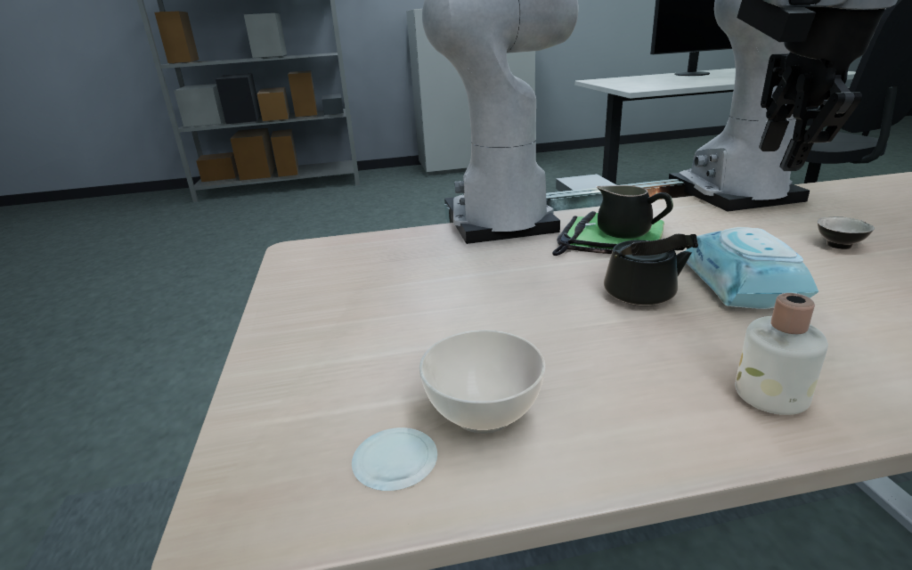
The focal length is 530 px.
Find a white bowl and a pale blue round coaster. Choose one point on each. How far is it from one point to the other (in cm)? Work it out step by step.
White bowl: at (499, 362), depth ~ 55.2 cm
Pale blue round coaster: at (388, 470), depth ~ 46.2 cm
Difference across the image ~ 13.0 cm
Depth difference = 55.2 - 46.2 = 9.0 cm
Distance = sqrt(difference across the image**2 + depth difference**2) = sqrt(13.0**2 + 9.0**2) = 15.8 cm
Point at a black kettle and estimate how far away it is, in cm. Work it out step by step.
Position in the image: (628, 281)
Edge pixels: (604, 278), (683, 266)
Size in pixels = sqrt((683 - 604)**2 + (278 - 266)**2) = 80 px
Actual size ~ 10.4 cm
Depth = focal length * actual size / size in pixels = 530 * 10.4 / 80 = 68.9 cm
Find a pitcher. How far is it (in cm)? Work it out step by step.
Position in the image: (619, 220)
Edge pixels: (598, 211), (669, 211)
Size in pixels = 669 - 598 = 71 px
Actual size ~ 11.0 cm
Depth = focal length * actual size / size in pixels = 530 * 11.0 / 71 = 82.1 cm
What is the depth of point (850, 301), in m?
0.684
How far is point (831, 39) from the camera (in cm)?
52.1
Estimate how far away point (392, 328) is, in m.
0.683
